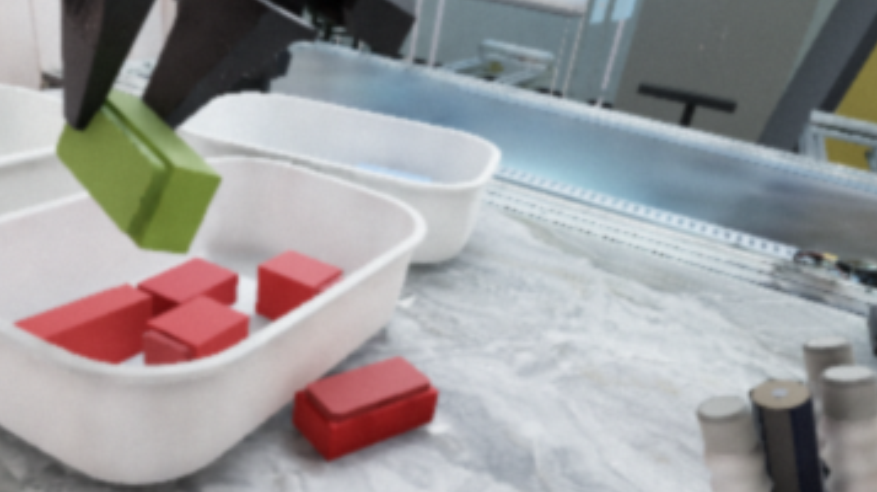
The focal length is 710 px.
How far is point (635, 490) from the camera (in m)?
0.335
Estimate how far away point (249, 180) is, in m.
0.471
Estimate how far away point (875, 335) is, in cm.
49.5
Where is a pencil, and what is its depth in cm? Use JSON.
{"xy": [789, 424], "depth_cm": 9.6}
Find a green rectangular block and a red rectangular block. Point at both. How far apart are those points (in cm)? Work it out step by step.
Green rectangular block: at (124, 161), depth ≈ 23.6 cm
Red rectangular block: at (369, 419), depth ≈ 32.7 cm
Offset across the image ≈ 12.6 cm
Depth offset = 32.7 − 23.6 = 9.1 cm
Straight-line distance = √(offset across the image² + depth offset²) = √(12.6² + 9.1²) = 15.5 cm
